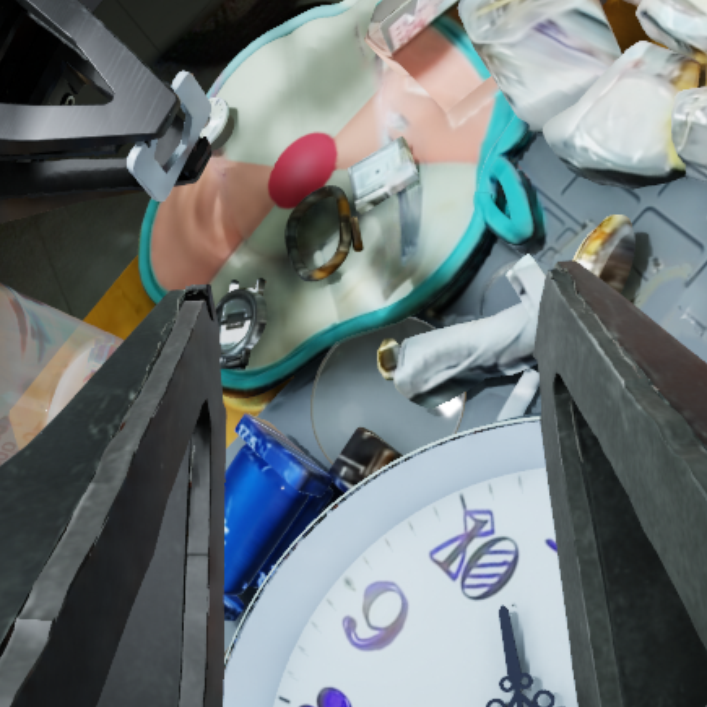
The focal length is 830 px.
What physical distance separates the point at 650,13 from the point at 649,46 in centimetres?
1.3

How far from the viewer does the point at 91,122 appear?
0.186 meters

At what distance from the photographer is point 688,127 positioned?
254 mm

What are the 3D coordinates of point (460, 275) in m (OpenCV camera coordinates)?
(0.042, -0.030, 0.322)

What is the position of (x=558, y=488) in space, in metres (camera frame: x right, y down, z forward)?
(0.024, 0.016, 0.096)

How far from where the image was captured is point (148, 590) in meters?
0.089

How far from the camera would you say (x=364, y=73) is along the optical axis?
37.4cm

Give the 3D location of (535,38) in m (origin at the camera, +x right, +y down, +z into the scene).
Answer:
(0.065, -0.109, 0.273)

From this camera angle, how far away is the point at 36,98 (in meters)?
0.227

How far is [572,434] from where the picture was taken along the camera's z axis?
95 mm

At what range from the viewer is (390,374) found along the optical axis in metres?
0.297

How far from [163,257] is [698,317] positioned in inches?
10.47

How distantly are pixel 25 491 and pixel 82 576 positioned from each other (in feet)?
0.037

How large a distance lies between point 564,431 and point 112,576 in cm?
5.6

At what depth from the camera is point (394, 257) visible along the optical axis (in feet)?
1.087

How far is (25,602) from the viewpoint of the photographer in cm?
5.0

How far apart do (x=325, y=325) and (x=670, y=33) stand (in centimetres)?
17.9

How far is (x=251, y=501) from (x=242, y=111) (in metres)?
0.212
